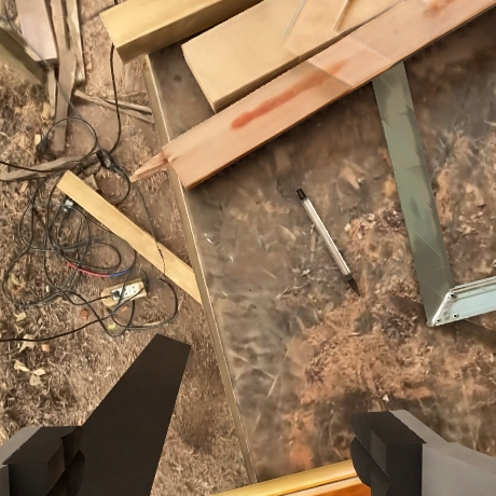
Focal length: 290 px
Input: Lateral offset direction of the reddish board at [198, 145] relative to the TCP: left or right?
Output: left
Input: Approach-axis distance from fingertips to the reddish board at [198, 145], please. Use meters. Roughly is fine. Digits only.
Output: 0.24
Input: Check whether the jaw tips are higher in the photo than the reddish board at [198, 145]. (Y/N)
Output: N.
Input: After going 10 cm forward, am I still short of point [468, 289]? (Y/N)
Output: Y.
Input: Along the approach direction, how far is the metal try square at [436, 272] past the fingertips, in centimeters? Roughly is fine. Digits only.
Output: 25
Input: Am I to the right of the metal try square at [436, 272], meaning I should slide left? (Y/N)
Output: N.
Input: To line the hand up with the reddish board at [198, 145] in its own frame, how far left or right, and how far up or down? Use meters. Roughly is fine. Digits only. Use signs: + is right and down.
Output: -0.02, -0.17
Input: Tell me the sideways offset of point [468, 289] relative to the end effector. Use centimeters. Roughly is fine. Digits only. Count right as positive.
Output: 30
